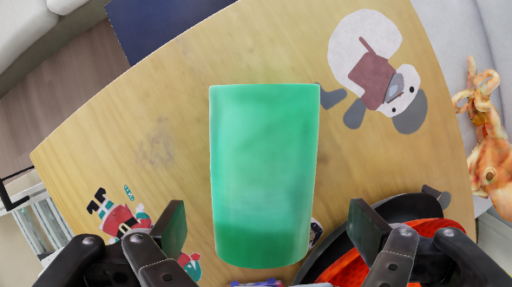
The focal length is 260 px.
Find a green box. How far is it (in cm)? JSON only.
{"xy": [279, 147], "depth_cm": 15.8}
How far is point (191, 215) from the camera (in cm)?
25.8
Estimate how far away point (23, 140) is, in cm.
124.9
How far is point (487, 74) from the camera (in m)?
0.55
